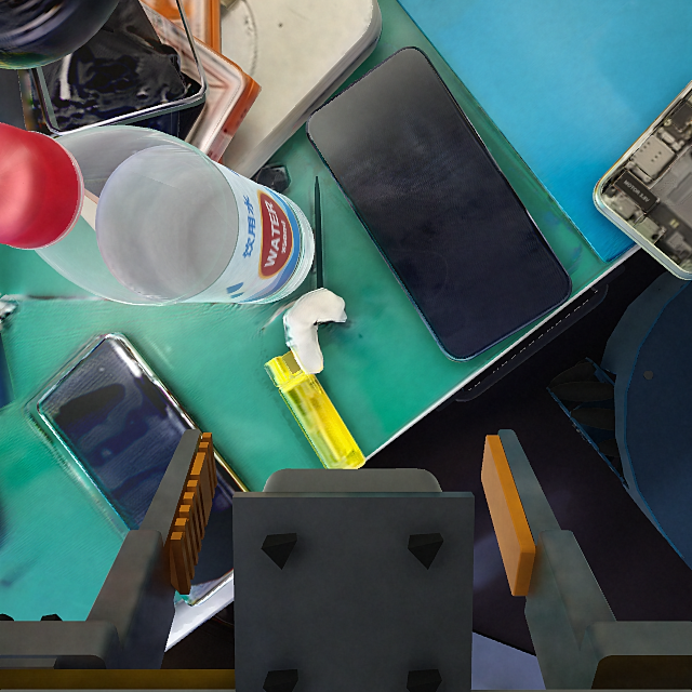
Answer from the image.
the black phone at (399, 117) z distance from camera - 0.36 m.
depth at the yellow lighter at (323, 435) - 0.38 m.
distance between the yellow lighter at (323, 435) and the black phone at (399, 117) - 0.18 m.
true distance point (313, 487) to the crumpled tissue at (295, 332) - 0.29 m.
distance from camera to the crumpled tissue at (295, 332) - 0.37 m.
